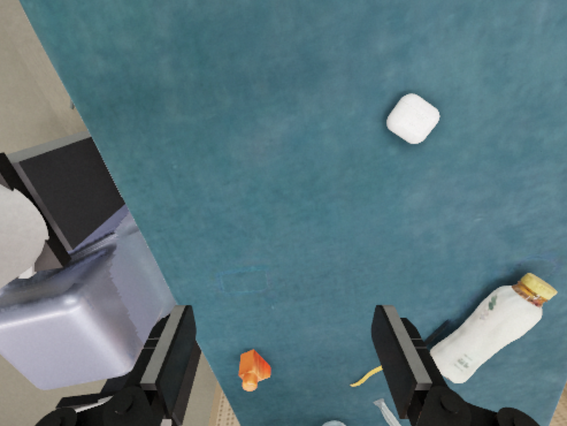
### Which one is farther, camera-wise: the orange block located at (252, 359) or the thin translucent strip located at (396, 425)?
the thin translucent strip

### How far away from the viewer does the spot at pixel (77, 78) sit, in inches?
12.0 in

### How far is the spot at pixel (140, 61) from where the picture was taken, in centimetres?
29.8 cm

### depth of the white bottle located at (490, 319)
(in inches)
17.2 in

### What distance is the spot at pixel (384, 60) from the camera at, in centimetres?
30.5 cm

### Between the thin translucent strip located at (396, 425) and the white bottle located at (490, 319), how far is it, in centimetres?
37.5 cm

